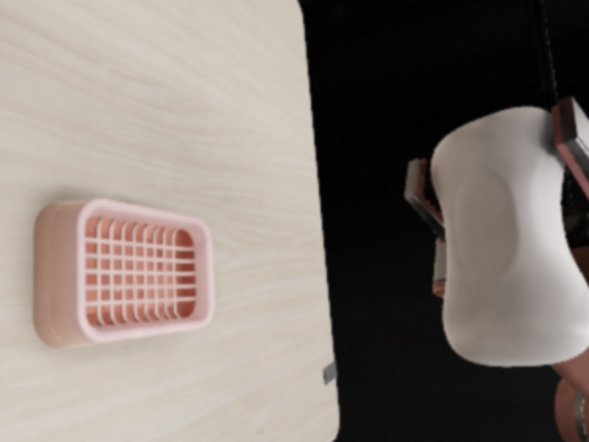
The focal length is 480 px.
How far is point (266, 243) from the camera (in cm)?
50.7
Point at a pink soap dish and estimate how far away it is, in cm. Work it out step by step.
Position in the image: (127, 262)
Endpoints: (33, 273), (213, 273)
Size in pixels = 213 - 33 = 180 px
Physical size ≈ 12.3 cm
Depth = focal length * physical size / size in pixels = 480 * 12.3 / 180 = 32.8 cm
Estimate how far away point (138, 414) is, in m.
0.321
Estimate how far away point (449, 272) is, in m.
0.172
